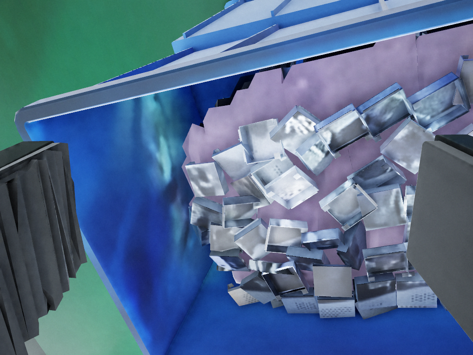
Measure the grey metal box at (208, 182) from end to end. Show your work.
True size ~ 4.3 cm
Edge pixels: (202, 162), (212, 195)
Size in pixels = sqrt((212 - 202)**2 + (195 - 162)**2) = 34 px
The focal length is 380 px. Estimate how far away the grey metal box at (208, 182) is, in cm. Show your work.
Depth = focal length * true size / size in pixels = 380 * 4.3 / 34 = 48.1 cm
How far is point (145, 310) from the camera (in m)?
0.471
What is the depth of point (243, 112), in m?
0.433
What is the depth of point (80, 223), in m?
0.393
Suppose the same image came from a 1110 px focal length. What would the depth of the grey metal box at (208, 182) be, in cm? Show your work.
Depth = focal length * true size / size in pixels = 1110 * 4.3 / 34 = 140.4 cm
